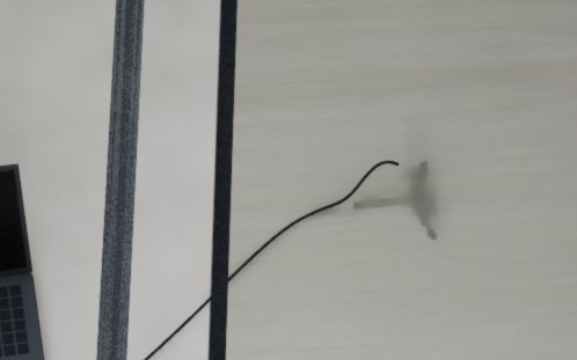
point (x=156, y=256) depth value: 448 centimetres
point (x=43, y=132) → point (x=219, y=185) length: 85 centimetres
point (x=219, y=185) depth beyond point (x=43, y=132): 81 centimetres
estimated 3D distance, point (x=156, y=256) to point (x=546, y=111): 63 centimetres
